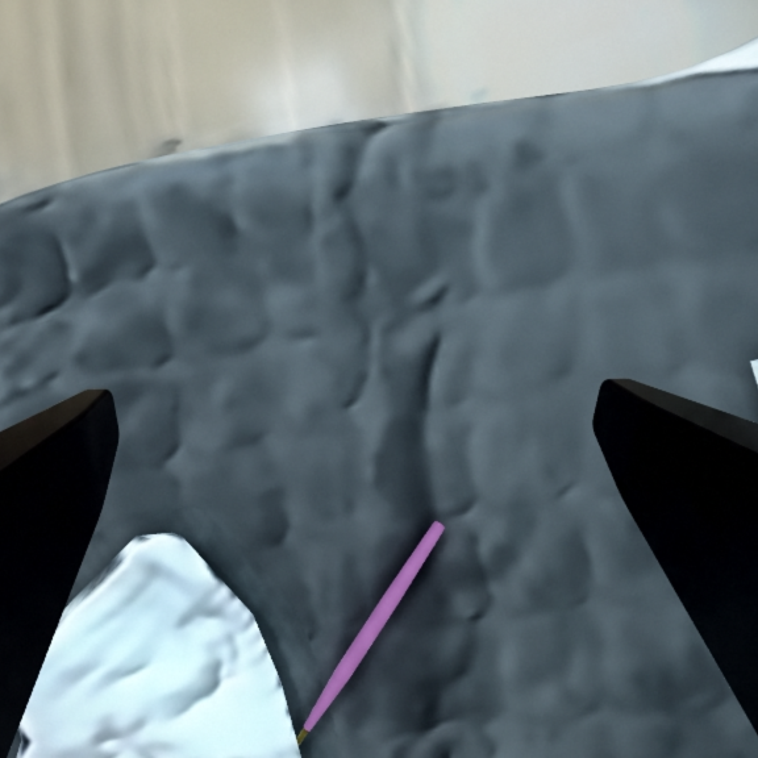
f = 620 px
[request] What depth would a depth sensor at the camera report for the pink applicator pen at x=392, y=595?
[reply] The camera is 272 mm from the pink applicator pen.
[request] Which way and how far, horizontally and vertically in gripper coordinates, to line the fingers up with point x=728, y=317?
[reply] The sideways and vertical offset from the gripper's axis to point x=728, y=317 is 170 mm right and 39 mm down.
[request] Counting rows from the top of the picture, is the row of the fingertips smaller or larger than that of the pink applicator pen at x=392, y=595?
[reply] The row number is smaller for the fingertips.
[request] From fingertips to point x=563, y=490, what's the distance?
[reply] Estimated at 193 mm.
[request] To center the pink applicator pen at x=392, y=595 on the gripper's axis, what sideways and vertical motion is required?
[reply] The in-plane displacement from the gripper axis to the pink applicator pen at x=392, y=595 amounts to 30 mm right and 151 mm down.
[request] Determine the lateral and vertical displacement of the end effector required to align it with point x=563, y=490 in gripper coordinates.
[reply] The in-plane displacement from the gripper axis to point x=563, y=490 amounts to 104 mm right and 109 mm down.
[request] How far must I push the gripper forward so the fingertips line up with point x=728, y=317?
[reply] 145 mm from the fingertips.
